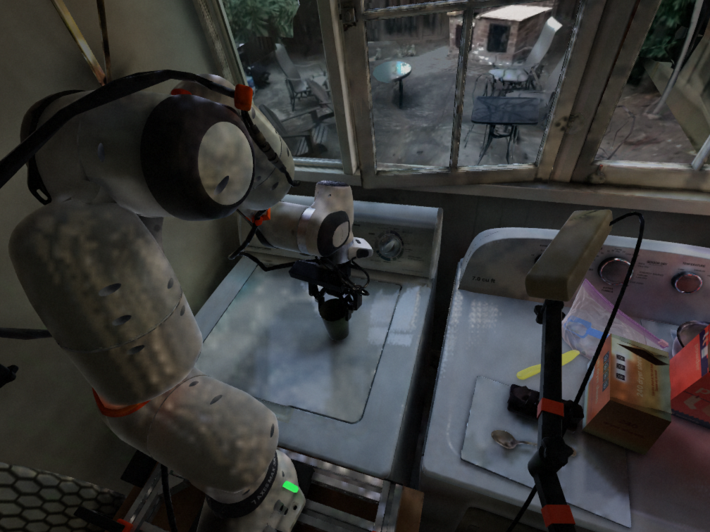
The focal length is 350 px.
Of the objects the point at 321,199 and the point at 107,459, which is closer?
the point at 321,199

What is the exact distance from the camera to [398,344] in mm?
926

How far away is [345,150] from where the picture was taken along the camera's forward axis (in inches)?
46.08

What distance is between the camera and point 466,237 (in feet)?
4.274

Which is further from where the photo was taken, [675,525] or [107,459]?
[107,459]

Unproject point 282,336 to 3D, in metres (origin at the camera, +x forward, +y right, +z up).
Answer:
(0.974, -0.203, -0.196)

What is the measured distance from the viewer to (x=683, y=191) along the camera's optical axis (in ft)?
3.196

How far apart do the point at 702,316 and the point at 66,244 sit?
4.003 feet

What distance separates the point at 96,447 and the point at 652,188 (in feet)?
5.494

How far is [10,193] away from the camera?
653mm

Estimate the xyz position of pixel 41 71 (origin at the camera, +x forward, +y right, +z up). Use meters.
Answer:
(0.673, -0.606, 0.377)

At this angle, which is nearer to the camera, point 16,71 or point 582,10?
point 16,71

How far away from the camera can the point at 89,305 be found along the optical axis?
27.1 cm

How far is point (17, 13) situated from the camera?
0.626 meters

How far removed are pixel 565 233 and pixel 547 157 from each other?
2.353ft

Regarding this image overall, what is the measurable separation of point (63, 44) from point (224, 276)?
0.765 m

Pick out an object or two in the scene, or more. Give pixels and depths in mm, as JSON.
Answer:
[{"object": "dryer knob", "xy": [686, 285], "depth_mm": 824}, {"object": "green cup", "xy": [327, 312], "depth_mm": 934}]

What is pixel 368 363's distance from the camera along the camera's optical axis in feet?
2.929
